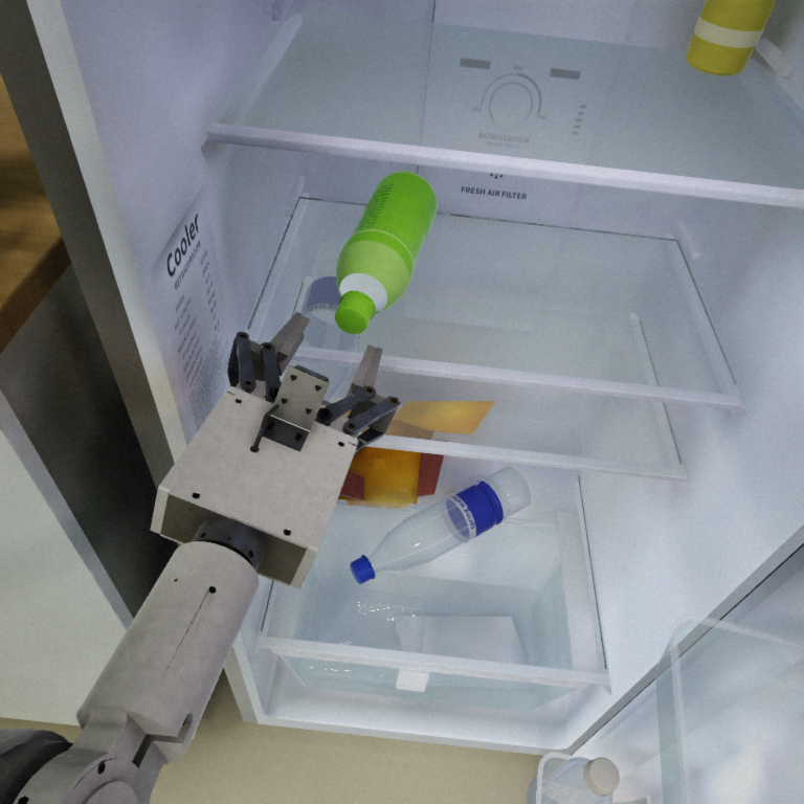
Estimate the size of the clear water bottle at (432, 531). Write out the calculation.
Physical size: about 26.0 cm
Edges: (371, 564), (526, 481)
Apparent size = sqrt((526 - 371)^2 + (564 - 481)^2) = 176 px
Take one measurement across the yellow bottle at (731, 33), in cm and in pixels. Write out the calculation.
Physical size: about 5.5 cm
Edges: (697, 21), (757, 42)
Apparent size = sqrt((757 - 697)^2 + (42 - 21)^2) = 64 px
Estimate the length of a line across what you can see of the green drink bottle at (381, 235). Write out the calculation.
Physical size: about 6.5 cm
Edges: (358, 224), (419, 254)
Apparent size = sqrt((419 - 358)^2 + (254 - 224)^2) = 68 px
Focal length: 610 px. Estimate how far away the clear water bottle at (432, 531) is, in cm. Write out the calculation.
Distance = focal length * physical size / apparent size = 610 * 26.0 / 176 = 90.1 cm
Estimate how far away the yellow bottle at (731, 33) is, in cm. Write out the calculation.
Distance = focal length * physical size / apparent size = 610 * 5.5 / 64 = 52.4 cm
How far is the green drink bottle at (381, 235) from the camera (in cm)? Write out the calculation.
Distance = focal length * physical size / apparent size = 610 * 6.5 / 68 = 58.3 cm
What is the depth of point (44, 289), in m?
0.423
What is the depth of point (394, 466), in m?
0.901
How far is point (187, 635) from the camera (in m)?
0.266
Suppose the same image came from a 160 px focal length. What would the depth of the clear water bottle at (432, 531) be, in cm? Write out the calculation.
Distance = focal length * physical size / apparent size = 160 * 26.0 / 176 = 23.6 cm
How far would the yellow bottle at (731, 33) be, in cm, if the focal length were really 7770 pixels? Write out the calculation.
Distance = focal length * physical size / apparent size = 7770 * 5.5 / 64 = 667.7 cm
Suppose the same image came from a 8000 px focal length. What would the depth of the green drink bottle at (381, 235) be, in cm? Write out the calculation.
Distance = focal length * physical size / apparent size = 8000 * 6.5 / 68 = 764.7 cm
